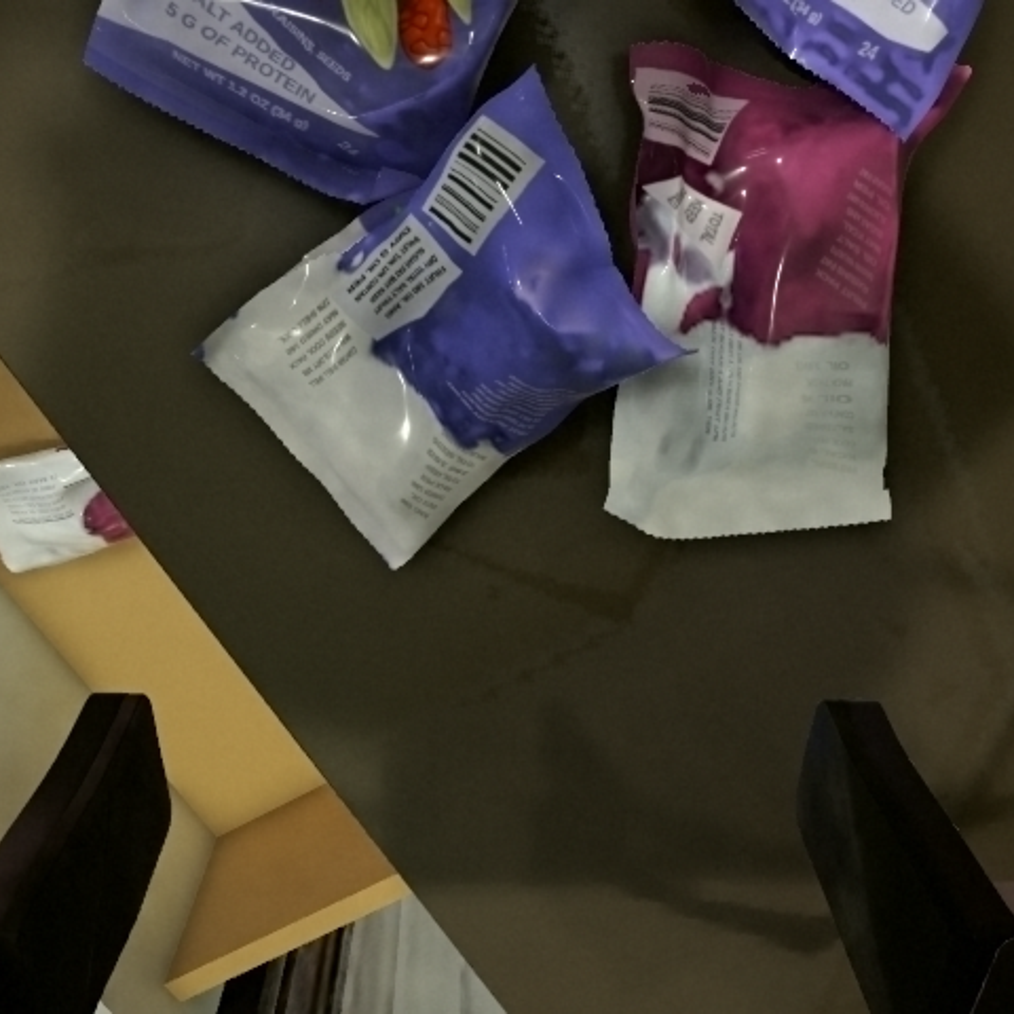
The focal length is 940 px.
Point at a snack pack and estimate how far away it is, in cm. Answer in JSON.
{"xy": [444, 398], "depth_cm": 22.3}
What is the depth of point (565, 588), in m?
0.27
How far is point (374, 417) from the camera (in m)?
0.23
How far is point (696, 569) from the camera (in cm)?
26.4
